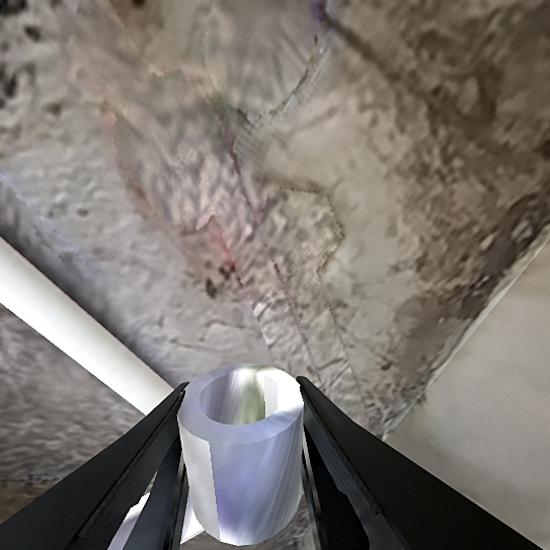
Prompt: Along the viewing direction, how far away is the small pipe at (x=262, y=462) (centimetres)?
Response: Around 5.8 cm.

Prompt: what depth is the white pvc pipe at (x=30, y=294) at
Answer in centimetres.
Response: It's about 14.1 cm away.

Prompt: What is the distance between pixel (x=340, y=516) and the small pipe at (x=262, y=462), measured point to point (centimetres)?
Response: 3.0 cm

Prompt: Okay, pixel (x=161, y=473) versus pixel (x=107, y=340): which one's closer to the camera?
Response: Pixel (x=161, y=473), I think.

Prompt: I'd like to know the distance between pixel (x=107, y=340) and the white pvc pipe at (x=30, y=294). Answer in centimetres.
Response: Just about 5.4 cm.

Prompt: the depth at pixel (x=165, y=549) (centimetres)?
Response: Estimated at 5.1 cm.

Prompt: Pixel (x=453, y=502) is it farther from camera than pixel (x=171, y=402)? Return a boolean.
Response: False

